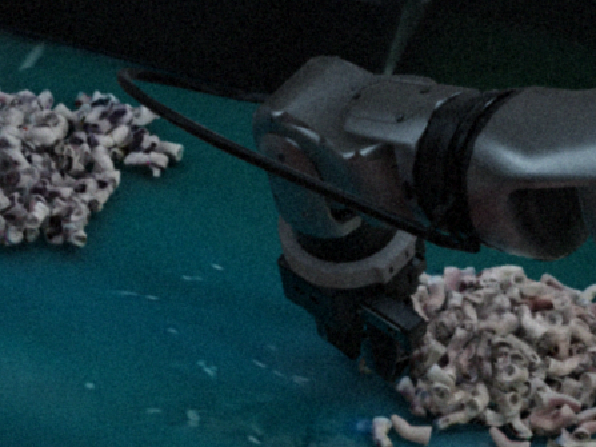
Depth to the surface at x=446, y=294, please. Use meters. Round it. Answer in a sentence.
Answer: Looking through the camera, the surface at x=446, y=294 is about 1.3 meters away.
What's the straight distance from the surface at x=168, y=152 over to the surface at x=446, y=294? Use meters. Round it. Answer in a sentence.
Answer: The Euclidean distance from the surface at x=168, y=152 to the surface at x=446, y=294 measures 0.2 meters.
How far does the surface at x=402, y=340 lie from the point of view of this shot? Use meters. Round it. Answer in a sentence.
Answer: Looking through the camera, the surface at x=402, y=340 is about 1.2 meters away.
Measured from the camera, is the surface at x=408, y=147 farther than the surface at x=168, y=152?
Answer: no
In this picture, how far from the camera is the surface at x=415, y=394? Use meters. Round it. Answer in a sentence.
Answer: The distance between the lens and the surface at x=415, y=394 is 1.3 meters.
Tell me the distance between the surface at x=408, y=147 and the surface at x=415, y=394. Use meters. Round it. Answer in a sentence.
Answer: Taking depth into account, the surface at x=408, y=147 and the surface at x=415, y=394 are 0.2 meters apart.
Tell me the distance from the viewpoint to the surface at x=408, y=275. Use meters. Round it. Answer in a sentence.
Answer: The distance from the camera to the surface at x=408, y=275 is 1.2 meters.
